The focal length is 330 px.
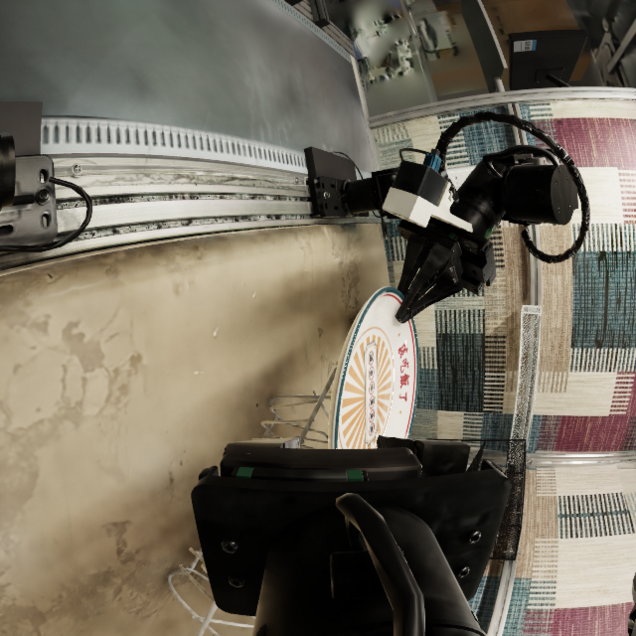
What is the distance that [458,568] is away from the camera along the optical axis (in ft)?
0.283

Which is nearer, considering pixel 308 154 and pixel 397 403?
pixel 397 403

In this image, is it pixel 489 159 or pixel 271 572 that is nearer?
pixel 271 572

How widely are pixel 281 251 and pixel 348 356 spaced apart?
29.7cm

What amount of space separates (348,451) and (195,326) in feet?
0.887

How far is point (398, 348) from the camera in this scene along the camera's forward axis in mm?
339

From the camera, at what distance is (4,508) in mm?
144

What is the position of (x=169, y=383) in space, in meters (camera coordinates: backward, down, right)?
(-0.305, 0.066, -0.150)

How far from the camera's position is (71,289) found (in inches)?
8.68

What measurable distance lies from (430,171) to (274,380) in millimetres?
333

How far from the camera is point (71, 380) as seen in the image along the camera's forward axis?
8.55 inches

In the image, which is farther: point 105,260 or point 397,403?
point 397,403

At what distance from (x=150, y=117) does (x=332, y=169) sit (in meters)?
0.369

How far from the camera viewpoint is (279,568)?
68mm

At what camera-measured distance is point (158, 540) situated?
267 millimetres

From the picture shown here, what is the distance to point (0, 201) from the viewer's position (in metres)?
0.084

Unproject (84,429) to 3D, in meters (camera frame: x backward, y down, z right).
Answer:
(-0.223, 0.096, -0.200)

